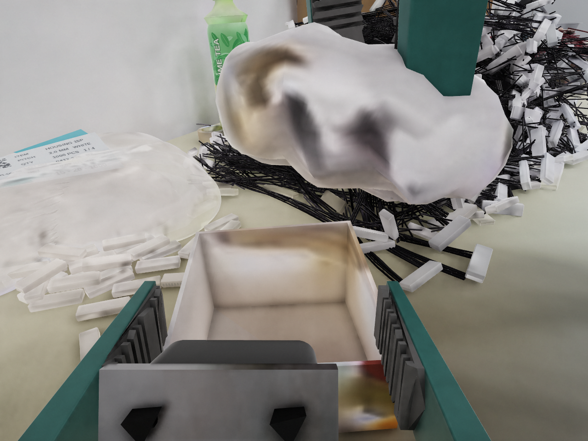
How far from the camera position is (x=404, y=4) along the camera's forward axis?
0.342 ft

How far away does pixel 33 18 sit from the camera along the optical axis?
1.399ft

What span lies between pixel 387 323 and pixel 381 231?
0.185 metres

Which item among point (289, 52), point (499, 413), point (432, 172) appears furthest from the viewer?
point (499, 413)

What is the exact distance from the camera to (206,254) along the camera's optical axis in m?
0.224

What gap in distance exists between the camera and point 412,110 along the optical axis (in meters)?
0.115

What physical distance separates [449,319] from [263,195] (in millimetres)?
233

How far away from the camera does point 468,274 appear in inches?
10.13

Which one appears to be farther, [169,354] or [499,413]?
[499,413]

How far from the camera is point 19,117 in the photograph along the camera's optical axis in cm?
43.5

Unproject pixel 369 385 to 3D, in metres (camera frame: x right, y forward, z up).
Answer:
(0.031, 0.157, -0.068)

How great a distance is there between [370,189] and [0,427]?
205 millimetres

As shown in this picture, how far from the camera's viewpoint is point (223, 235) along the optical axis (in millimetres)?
218

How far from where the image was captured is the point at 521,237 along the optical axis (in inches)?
12.13

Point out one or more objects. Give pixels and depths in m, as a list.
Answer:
- small white block [105, 305]: 0.251 m

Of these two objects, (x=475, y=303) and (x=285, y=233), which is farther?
(x=475, y=303)

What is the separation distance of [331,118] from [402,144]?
0.027 metres

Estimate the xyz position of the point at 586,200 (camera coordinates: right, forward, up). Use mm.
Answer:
(274, 360, 19)
